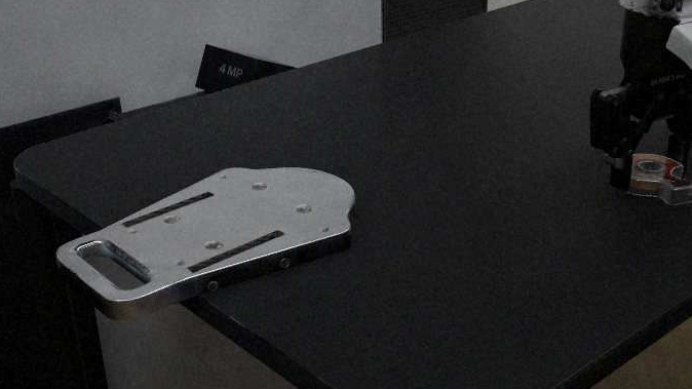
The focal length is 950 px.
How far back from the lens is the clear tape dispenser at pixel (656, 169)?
Roughly 94.1 centimetres
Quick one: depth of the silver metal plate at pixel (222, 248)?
Roughly 82.6 centimetres
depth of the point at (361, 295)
Roughly 78.8 centimetres
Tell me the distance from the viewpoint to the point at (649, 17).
Roughly 84.5 centimetres
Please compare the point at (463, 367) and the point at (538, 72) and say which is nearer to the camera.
The point at (463, 367)
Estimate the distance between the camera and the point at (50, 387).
Roughly 170.9 centimetres
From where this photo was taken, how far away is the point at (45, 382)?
Roughly 169.8 centimetres
